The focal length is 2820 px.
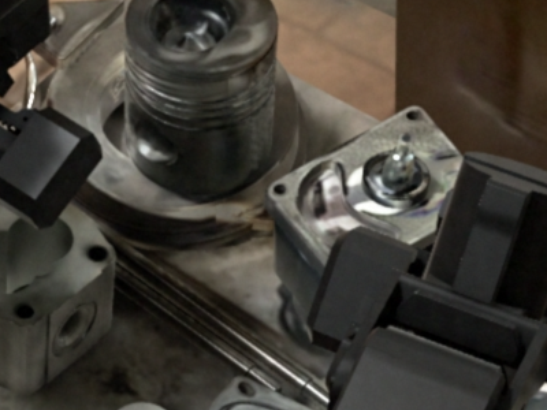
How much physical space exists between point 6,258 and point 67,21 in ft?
0.683

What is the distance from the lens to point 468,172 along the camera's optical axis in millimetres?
1264

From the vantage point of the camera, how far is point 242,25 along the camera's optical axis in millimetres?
1772

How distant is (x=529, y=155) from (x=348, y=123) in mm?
249

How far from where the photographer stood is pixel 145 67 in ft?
5.755

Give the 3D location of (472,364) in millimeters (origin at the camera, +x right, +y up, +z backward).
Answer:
(85, -68, -1215)

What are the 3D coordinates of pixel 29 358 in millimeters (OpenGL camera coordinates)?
(-151, -95, -1737)

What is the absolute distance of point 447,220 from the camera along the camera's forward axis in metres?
1.273

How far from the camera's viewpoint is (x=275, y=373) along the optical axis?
1781 mm

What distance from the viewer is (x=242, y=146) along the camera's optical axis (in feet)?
5.936

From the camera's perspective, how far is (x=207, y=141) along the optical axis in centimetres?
179.1

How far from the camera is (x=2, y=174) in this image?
1614mm

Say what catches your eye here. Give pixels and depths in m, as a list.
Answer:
- grey piston [186, 28]: 1.800 m

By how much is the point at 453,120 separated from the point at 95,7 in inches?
13.85
